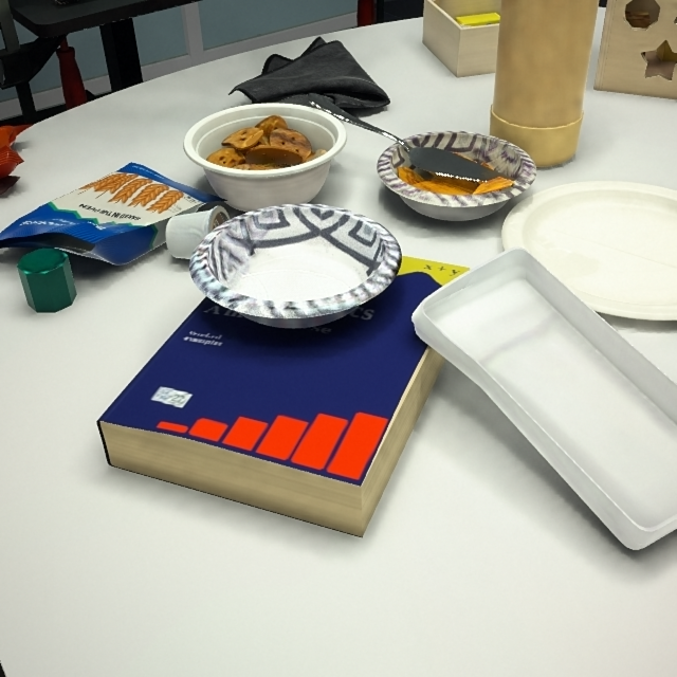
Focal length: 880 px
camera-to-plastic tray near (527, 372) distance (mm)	601
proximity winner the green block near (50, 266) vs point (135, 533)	point (135, 533)
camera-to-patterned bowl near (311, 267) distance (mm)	685
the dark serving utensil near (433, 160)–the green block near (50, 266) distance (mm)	376
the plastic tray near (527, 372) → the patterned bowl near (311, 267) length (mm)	189
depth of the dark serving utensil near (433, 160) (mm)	861
